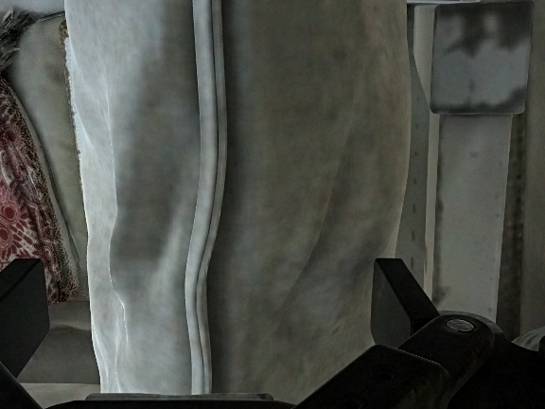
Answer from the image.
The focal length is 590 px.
> Distance, the point at (x=505, y=359) to the point at (x=262, y=145) (cm)?
6.4 centimetres
> Distance, the point at (x=175, y=184) to the point at (x=467, y=299) (cm)?
10.8 centimetres
> Distance, the point at (x=22, y=44) to the point at (x=430, y=387) (cm)?
74.2 centimetres
